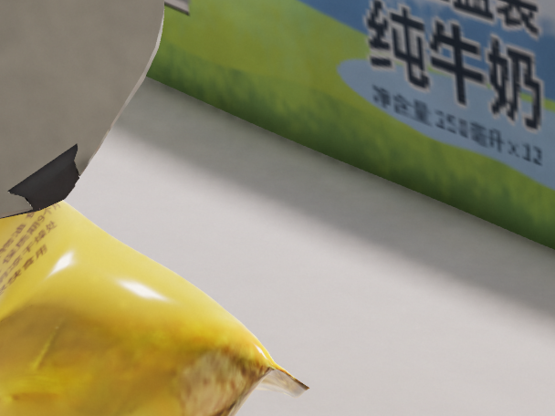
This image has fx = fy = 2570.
The point at (x=540, y=81) sits 22.7 inches from the camera.
Measured in 3D, the distance from the point at (x=107, y=126) to the point at (x=361, y=245) is 8.8 inches.
Taking depth into account, the point at (x=540, y=81) and the point at (x=286, y=342) are 4.3 inches apart.
The point at (x=286, y=342) has a depth from the camera of 19.7 inches.
In this image, the depth of the point at (x=340, y=352) is roughly 19.6 inches.
Along the depth axis, the point at (x=361, y=245) lies beyond the point at (x=107, y=126) by 8.6 inches.
